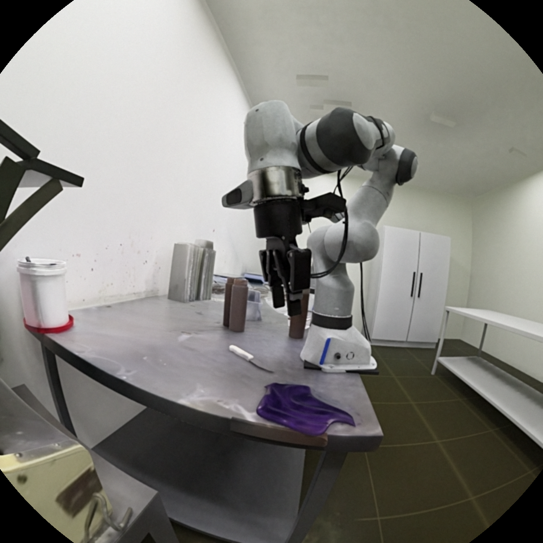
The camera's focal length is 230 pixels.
- Is the purple cloth @ (286, 399) out past 0.8 m from the camera? (yes/no)
- no
- What's the distance from my viewpoint to the open brown bottle @ (236, 324)?
- about 0.794 m
- nearer the camera? the red lid @ (27, 327) or the point at (287, 110)
- the point at (287, 110)
- How far from the open brown bottle @ (236, 324) is the purple cloth @ (286, 399)?
- about 0.440 m
- Is the point at (224, 527) nearer the camera than the point at (198, 306), or is it the reverse?
- the point at (224, 527)
- Please verify whether the lens is less than 0.13 m from the point at (342, 108). (yes/no)
- no
- How far off is the point at (349, 407) from whoever took this picture?
- about 0.374 m
- what is distance between the point at (342, 108) and the point at (198, 306)
- about 1.074 m
